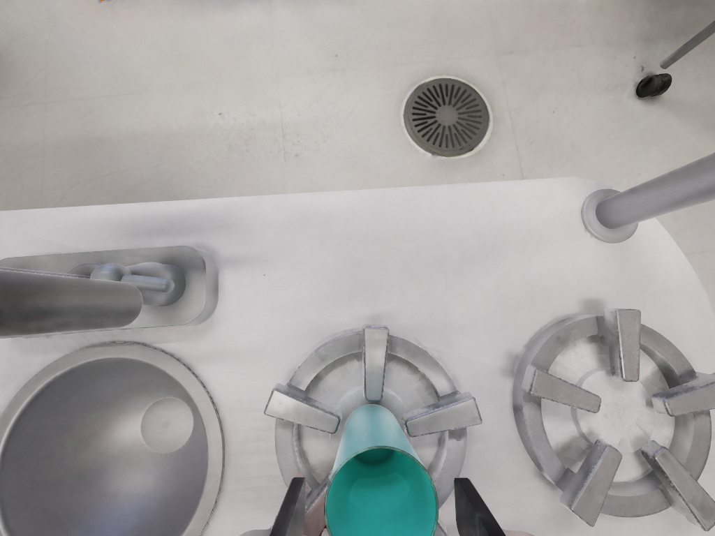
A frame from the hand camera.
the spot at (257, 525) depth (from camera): 185 mm
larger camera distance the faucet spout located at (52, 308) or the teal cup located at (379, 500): the teal cup
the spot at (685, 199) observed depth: 159 mm
